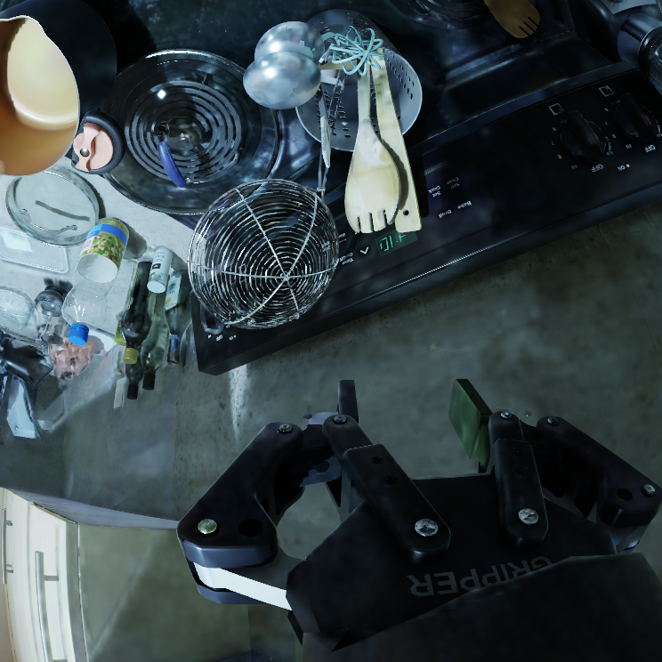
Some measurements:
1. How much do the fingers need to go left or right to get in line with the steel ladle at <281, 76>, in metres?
left: 0.074
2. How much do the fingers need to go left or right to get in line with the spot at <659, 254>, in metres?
right: 0.353
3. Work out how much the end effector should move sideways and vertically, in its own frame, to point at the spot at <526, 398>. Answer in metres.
right: 0.182 / down: 0.088
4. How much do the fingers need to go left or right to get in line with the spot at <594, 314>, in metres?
right: 0.263
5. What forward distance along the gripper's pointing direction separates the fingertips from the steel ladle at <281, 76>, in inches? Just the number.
4.4
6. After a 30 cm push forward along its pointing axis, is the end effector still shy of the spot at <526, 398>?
No
